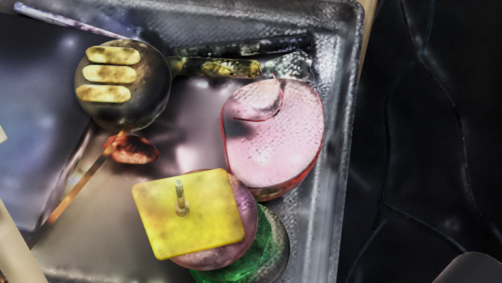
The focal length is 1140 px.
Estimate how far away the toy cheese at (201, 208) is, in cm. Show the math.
Physical size ≈ 7.7 cm
Opposite edges: (143, 223), (235, 201)
Size in the image = √((235 − 143)² + (223 − 201)²) = 95 px
Distance from the camera = focal length × physical size / size in the image = 1140 × 7.7 / 95 = 92.4 cm
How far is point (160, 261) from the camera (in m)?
0.951
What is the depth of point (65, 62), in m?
1.021
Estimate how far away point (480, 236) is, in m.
1.692
